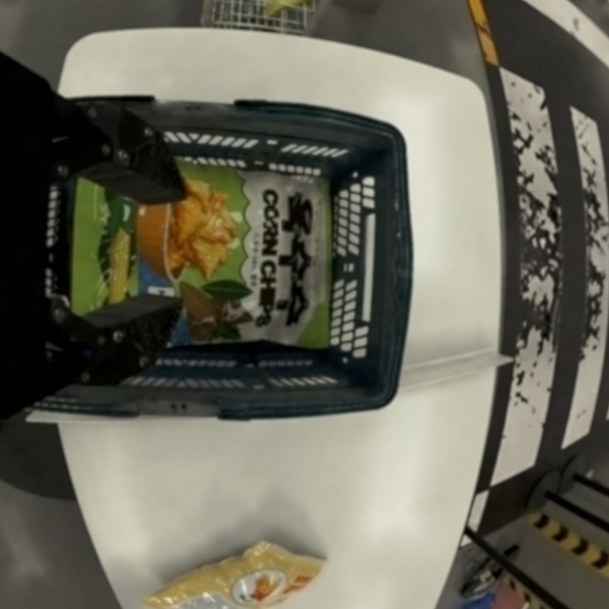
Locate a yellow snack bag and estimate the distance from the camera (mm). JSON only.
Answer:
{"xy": [186, 599], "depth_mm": 327}

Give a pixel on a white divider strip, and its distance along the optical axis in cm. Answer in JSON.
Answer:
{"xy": [413, 378], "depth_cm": 40.1}

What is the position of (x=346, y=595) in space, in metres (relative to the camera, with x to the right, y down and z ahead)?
(0.080, 0.508, 0.457)

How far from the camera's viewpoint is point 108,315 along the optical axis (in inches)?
5.27

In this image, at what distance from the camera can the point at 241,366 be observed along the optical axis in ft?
0.993

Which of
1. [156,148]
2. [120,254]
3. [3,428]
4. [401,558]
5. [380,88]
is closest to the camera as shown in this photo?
[156,148]

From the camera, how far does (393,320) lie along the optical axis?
0.225 m

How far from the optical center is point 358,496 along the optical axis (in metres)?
0.432

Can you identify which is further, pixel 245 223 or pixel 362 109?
pixel 362 109

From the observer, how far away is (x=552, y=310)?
1.562 m

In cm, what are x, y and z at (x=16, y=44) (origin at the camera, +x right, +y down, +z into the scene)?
(-111.8, -99.6, 73.6)

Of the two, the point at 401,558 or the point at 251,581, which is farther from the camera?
the point at 401,558

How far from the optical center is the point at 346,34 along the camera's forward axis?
3.626 ft

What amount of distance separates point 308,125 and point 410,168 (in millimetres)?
242

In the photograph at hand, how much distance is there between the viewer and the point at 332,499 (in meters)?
0.420

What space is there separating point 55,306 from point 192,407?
0.137 metres

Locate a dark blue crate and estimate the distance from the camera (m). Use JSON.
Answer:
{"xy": [259, 122], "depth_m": 0.203}

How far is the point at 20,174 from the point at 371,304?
0.241m

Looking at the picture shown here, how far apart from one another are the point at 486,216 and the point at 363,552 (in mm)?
540

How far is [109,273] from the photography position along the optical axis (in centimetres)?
22.2
